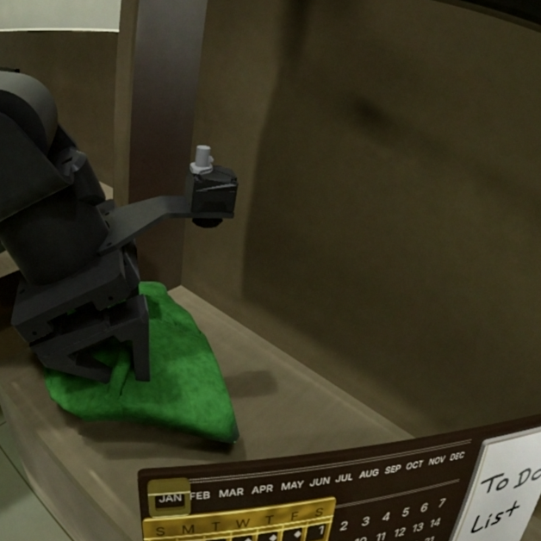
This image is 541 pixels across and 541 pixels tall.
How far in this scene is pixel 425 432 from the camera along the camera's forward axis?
0.36 metres

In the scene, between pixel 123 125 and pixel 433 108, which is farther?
pixel 123 125

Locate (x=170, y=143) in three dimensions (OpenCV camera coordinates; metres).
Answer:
(-0.089, -0.117, 0.399)

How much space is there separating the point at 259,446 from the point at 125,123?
285 millimetres

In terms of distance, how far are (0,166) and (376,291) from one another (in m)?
0.28

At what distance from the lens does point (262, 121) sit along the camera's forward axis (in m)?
0.36

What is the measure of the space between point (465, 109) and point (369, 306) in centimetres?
17.0

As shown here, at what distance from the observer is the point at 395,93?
0.29 metres

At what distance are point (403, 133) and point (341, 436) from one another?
24.0cm

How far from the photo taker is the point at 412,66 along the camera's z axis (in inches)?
10.83

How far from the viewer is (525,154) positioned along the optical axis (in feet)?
0.81

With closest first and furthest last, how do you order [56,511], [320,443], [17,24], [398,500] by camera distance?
[398,500]
[320,443]
[56,511]
[17,24]

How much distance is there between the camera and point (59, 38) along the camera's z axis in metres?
0.48

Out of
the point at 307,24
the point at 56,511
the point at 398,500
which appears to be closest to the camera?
the point at 398,500

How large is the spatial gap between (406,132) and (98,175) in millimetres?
370

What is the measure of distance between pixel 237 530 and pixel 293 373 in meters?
0.24

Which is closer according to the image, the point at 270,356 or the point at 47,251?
the point at 47,251

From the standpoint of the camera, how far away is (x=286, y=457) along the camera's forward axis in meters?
0.18

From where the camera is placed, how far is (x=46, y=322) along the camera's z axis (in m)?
0.21

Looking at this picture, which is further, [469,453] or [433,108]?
[433,108]

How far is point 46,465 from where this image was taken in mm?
329

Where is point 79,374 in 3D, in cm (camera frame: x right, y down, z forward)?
(-11.2, 5.9, 24.5)

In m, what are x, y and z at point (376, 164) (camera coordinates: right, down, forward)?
(0.076, -0.077, 0.317)
